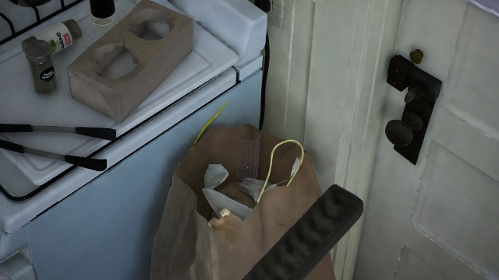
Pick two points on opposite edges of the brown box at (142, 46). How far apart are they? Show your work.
Actual size ≈ 23.2 cm
Edges: (84, 104), (177, 12)
Size in the image = √((177 - 84)² + (104 - 12)²) = 131 px
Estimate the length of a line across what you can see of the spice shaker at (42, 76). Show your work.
Actual size ≈ 4.3 cm
Edges: (30, 78), (56, 74)
Size in the image = √((56 - 30)² + (78 - 74)²) = 26 px
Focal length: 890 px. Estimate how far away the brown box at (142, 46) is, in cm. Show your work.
Depth = focal length × actual size / size in the image = 890 × 23.2 / 131 = 157.6 cm
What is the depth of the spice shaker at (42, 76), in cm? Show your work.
Depth = focal length × actual size / size in the image = 890 × 4.3 / 26 = 147.2 cm
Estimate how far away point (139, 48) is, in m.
1.51
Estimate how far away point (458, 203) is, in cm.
178.0
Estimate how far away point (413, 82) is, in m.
1.63
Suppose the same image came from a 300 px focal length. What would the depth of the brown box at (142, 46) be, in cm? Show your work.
Depth = focal length × actual size / size in the image = 300 × 23.2 / 131 = 53.1 cm
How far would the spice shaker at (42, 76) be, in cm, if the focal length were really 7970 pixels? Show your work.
Depth = focal length × actual size / size in the image = 7970 × 4.3 / 26 = 1318.1 cm
